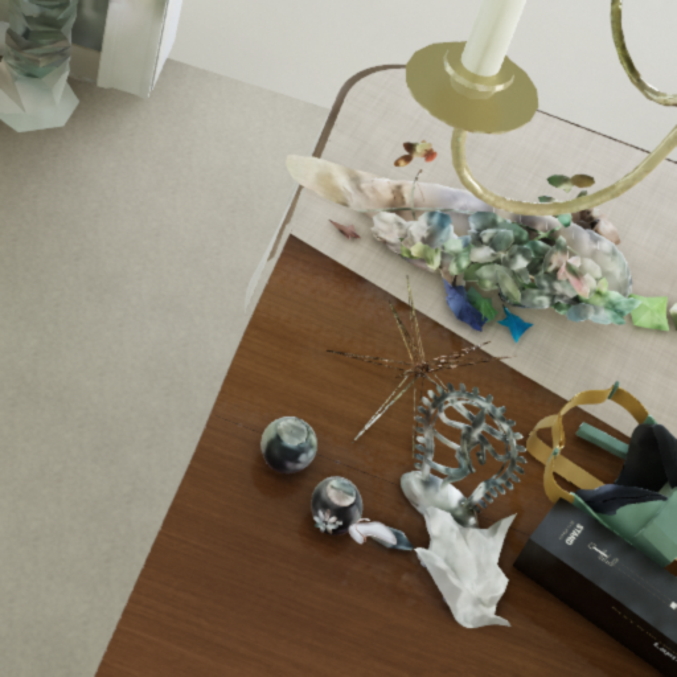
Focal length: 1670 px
what depth is the artificial foliage arrangement seen at (459, 249) at
Reply in plain English. The range from the camera to the artificial foliage arrangement seen at (459, 249) is 2.27 m.
What distance is there between the vr headset seen at (637, 515) and the dark blue crumpled decoration seen at (466, 310)? Reply in plain English. The dark blue crumpled decoration seen at (466, 310) lies at a distance from the vr headset seen at (637, 515) of about 0.40 m.
depth of the dark blue crumpled decoration seen at (466, 310)
Reply in plain English. The dark blue crumpled decoration seen at (466, 310) lies at roughly 2.27 m from the camera.
How far does the camera sit from the vr headset seen at (637, 515)? Reply in plain English. The vr headset seen at (637, 515) has a depth from the camera of 2.02 m.
Let me know the depth of the crumpled white tissue seen at (476, 585). Reply in plain English. The distance from the camera to the crumpled white tissue seen at (476, 585) is 1.98 m.
Can you estimate how far the artificial foliage arrangement seen at (459, 249) is from the crumpled white tissue seen at (476, 585)? Reply in plain English. Between the crumpled white tissue seen at (476, 585) and the artificial foliage arrangement seen at (459, 249), the distance is 0.50 m.
What's the range from the camera to the long black box seen at (632, 618)? Reply in plain English. In camera coordinates, the long black box seen at (632, 618) has a depth of 1.97 m.
